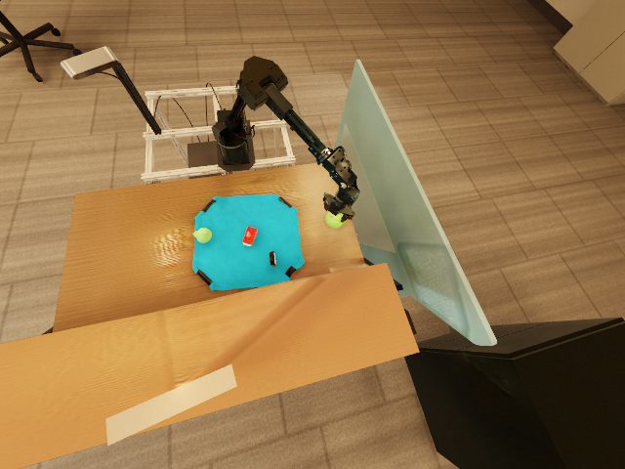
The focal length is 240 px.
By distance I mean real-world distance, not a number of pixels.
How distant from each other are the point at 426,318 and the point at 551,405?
757mm

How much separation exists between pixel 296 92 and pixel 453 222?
1.643 metres

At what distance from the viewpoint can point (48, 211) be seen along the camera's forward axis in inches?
55.54

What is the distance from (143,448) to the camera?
40.50 inches

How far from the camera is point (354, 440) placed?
111.1cm

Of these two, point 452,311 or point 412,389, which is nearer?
point 452,311

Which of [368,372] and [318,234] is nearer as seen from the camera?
[318,234]

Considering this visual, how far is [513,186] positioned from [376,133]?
5.298 ft

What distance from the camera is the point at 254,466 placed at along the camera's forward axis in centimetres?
104.0

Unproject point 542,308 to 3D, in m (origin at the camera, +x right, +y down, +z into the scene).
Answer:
(1.419, 0.455, 1.461)

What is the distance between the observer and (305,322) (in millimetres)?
500

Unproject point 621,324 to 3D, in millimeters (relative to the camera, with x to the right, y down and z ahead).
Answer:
(944, 276, 723)

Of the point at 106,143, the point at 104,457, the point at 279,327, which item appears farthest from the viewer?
the point at 106,143

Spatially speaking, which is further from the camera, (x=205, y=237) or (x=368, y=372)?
(x=368, y=372)

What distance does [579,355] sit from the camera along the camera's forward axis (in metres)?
0.674

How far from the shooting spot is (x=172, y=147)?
1.683 metres

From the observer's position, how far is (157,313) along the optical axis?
0.481 meters

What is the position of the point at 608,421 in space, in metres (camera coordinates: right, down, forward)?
(0.767, 0.484, 0.613)

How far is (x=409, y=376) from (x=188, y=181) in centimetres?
137.3

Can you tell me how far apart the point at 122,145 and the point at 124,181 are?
315 millimetres

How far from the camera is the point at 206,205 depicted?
2.364 feet

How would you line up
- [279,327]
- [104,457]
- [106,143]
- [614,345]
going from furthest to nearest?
[106,143], [104,457], [614,345], [279,327]

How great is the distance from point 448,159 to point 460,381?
1.617m
